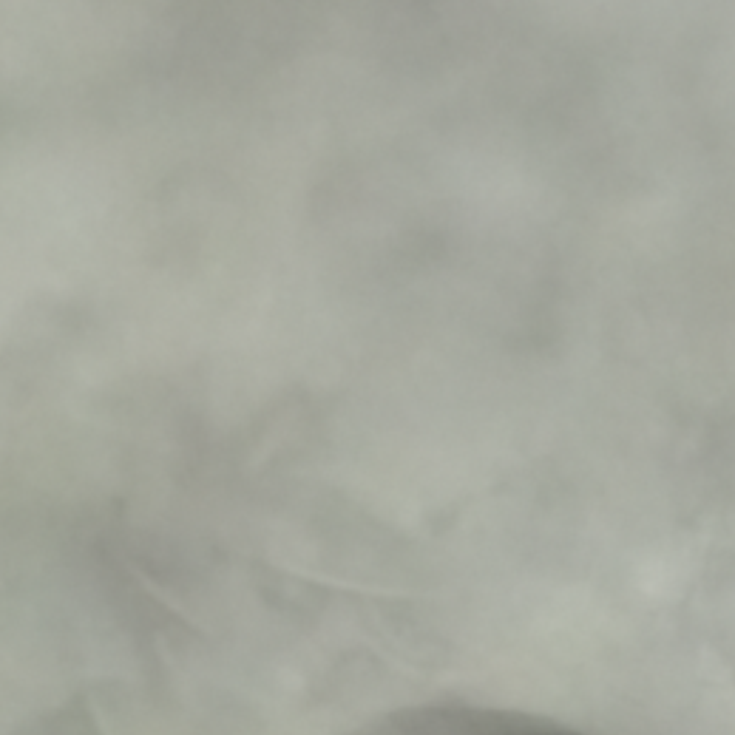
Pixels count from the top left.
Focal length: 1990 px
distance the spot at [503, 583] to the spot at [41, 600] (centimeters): 11
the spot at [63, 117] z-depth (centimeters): 47
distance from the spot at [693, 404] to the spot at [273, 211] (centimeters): 11
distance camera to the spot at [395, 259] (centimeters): 45
